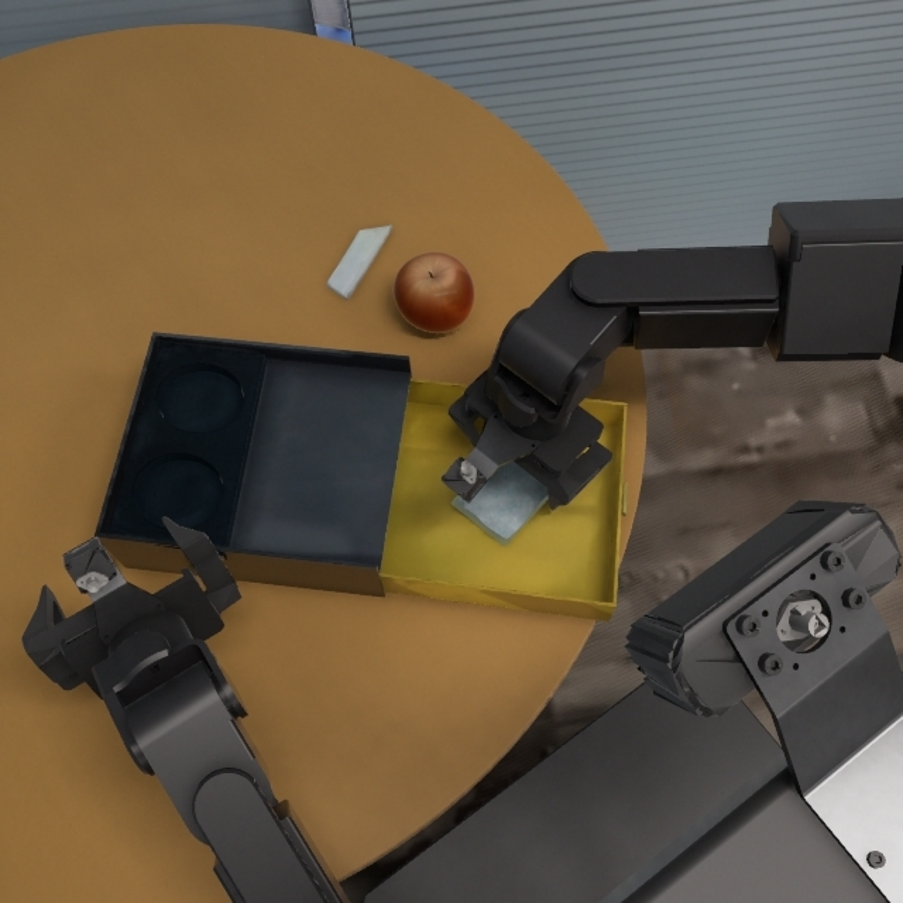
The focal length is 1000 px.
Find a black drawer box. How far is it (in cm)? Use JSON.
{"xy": [306, 467], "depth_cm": 89.0}
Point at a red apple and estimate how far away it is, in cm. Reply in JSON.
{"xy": [440, 301], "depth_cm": 95.4}
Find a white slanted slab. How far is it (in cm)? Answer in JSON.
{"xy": [343, 287], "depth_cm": 103.6}
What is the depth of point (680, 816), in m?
1.277
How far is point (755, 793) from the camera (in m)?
0.349
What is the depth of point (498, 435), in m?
0.818
